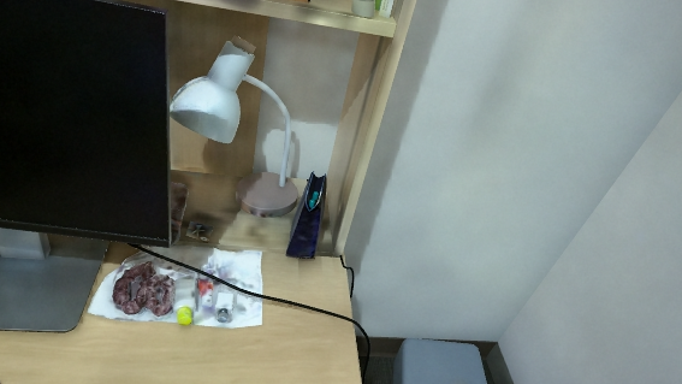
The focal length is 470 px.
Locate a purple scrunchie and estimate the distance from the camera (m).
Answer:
(129,276), 0.807 m

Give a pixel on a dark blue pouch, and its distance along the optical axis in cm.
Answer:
[303,217], 88.9 cm

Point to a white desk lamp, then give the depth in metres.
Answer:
(207, 94), 0.761 metres

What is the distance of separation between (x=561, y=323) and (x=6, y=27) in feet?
4.844

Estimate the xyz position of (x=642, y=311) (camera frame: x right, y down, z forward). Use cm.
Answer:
(72.7, 28.7, 113.3)

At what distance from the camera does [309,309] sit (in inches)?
33.82

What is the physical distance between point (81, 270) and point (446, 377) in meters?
1.172

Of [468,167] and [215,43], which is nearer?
[215,43]

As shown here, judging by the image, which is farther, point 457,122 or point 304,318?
point 457,122

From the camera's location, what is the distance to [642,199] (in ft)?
3.830

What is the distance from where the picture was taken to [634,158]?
120.6cm

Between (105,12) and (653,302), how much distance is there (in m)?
1.243

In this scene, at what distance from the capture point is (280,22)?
2.966 ft

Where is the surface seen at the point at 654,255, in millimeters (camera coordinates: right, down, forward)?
(744, 151, 1117)

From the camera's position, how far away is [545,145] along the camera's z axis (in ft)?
3.798

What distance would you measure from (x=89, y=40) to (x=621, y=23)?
0.985 metres

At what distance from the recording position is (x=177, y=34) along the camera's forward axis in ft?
2.887

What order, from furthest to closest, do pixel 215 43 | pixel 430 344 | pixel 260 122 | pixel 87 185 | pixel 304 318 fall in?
pixel 430 344 > pixel 260 122 > pixel 215 43 > pixel 304 318 > pixel 87 185

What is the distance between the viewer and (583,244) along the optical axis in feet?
4.422

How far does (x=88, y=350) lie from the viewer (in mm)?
714
